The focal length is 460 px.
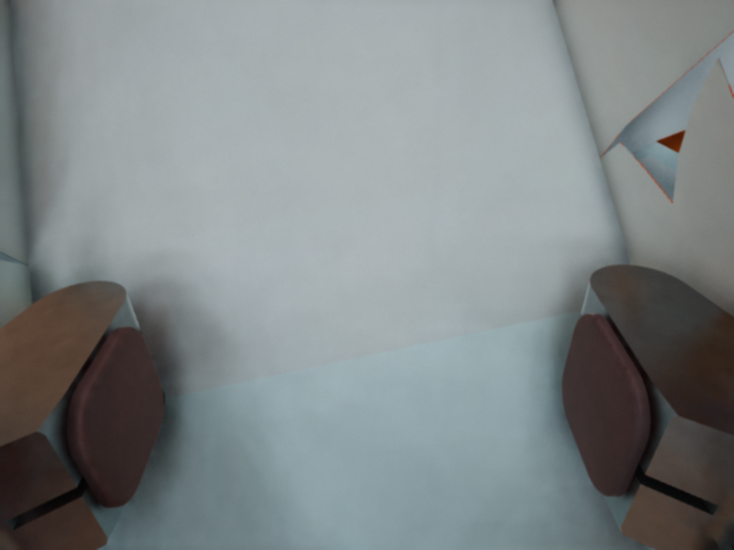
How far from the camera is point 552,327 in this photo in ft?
0.428

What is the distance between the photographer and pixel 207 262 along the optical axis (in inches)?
5.29

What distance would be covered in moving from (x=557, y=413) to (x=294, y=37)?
136 millimetres

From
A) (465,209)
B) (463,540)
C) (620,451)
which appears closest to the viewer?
(620,451)

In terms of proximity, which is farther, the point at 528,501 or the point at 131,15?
the point at 131,15

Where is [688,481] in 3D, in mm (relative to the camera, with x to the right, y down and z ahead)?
(52, 34, 75)

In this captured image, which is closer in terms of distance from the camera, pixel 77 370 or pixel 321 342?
pixel 77 370

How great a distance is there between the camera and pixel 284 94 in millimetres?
143

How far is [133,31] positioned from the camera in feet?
0.483

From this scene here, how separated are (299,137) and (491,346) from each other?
0.084 meters

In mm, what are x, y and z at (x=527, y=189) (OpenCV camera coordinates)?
(47, -25, 137)

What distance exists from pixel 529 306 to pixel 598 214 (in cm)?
3.5

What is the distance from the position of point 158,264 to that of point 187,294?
0.042 feet

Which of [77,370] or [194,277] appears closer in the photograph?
[77,370]

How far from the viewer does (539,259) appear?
134mm

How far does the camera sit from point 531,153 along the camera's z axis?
0.139 meters

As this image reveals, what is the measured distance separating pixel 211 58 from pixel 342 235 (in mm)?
71

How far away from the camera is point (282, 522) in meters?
0.119

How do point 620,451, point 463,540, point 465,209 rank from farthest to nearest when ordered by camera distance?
point 465,209, point 463,540, point 620,451

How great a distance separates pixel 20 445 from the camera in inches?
2.84

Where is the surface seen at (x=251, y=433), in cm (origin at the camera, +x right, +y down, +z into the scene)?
(-3.1, 4.3, 12.5)

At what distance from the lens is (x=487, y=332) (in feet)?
0.428

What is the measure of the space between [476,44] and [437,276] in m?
0.075
